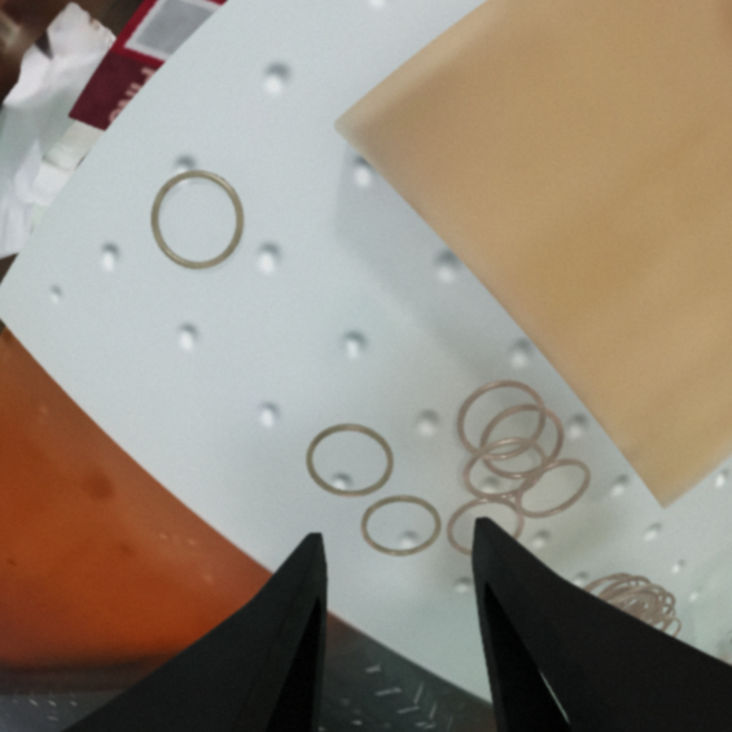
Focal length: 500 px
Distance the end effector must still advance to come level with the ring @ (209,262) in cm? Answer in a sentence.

For the fingertips to be even with the ring @ (209,262), the arm must advance 1.1 cm.

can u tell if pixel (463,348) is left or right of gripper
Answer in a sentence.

Pixel (463,348) lies to the gripper's right.

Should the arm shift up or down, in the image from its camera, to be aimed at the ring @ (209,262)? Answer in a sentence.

In the camera picture, the jaws need to travel toward the ring @ (209,262) by going up.

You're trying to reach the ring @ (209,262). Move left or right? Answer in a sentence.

With the gripper as reference, the ring @ (209,262) sits to the left.

